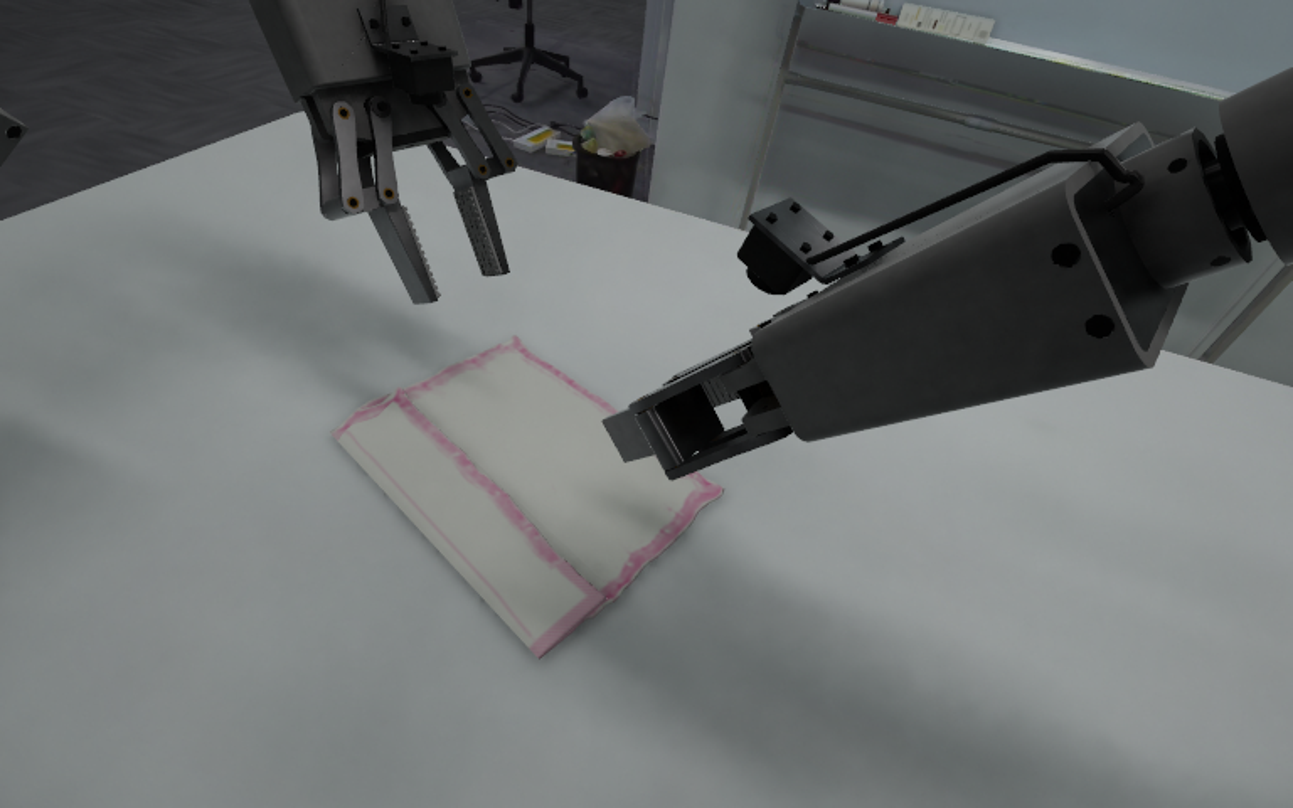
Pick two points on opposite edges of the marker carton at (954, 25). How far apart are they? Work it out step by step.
Actual span ≈ 18.2 cm
Opposite edges: (900, 14), (989, 32)
Apparent span = √((989 - 900)² + (32 - 14)²) = 91 px
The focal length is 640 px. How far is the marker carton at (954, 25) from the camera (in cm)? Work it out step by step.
Distance from the camera = focal length × actual span / apparent span = 640 × 18.2 / 91 = 128.0 cm
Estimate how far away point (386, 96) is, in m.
0.341
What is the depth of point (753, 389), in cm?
23.9
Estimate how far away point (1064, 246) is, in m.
0.131
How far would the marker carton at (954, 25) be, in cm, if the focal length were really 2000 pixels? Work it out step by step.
Distance from the camera = focal length × actual span / apparent span = 2000 × 18.2 / 91 = 400.0 cm
